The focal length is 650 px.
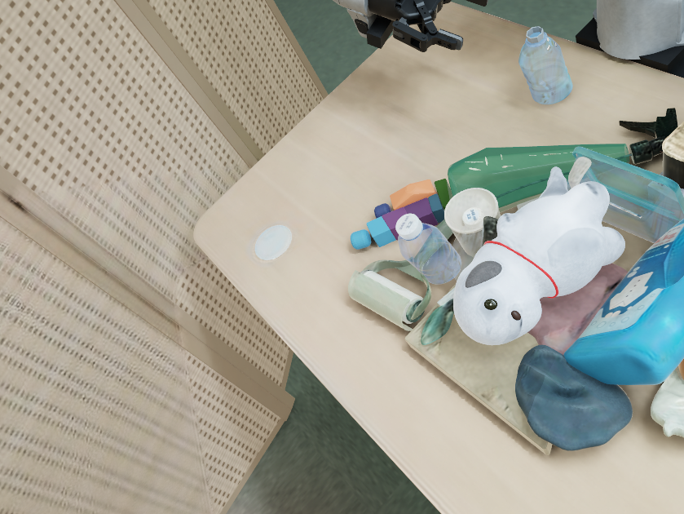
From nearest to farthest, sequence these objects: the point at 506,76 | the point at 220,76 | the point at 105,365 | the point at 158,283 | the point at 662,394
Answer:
the point at 662,394 → the point at 506,76 → the point at 105,365 → the point at 158,283 → the point at 220,76

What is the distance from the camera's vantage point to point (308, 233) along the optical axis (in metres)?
1.096

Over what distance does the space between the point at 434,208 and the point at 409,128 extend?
0.730 ft

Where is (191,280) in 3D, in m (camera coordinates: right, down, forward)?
(-0.335, 0.052, 1.460)

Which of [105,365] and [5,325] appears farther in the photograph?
[105,365]

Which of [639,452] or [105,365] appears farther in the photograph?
[105,365]

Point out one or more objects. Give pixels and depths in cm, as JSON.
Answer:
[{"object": "clear bottle", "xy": [536, 66], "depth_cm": 96.5}, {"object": "white plush toy", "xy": [529, 240], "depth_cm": 73.8}, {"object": "pale green cylinder", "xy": [363, 290], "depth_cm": 92.0}, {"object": "blue pump bottle", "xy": [634, 316], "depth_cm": 69.0}]

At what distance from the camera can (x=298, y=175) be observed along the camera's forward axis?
3.893 ft

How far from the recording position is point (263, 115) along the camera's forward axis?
1.701 metres

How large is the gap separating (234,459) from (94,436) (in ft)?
1.468

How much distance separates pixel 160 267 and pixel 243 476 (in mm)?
648

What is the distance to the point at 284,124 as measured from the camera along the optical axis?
1.793 metres

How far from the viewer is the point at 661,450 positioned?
2.269 feet

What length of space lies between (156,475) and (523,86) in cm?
111.2

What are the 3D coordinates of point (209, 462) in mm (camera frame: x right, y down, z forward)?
(-323, 499, 1574)

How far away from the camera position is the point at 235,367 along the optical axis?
159.6 cm

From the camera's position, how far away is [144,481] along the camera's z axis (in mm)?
1416

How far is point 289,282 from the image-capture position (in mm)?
1053
